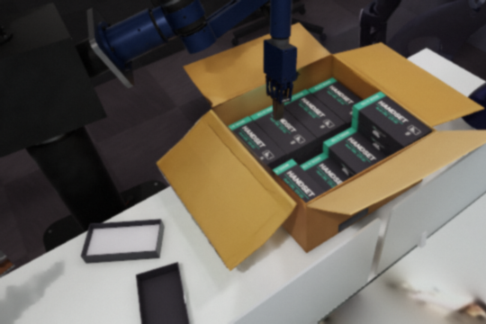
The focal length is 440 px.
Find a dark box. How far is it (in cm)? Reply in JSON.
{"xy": [164, 298], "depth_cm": 109.2}
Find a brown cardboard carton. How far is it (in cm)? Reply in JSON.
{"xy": [244, 214], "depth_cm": 105.8}
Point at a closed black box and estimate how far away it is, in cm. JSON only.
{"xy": [370, 135], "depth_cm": 122.8}
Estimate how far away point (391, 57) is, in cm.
143.2
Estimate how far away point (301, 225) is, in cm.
108.9
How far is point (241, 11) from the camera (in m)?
1.198
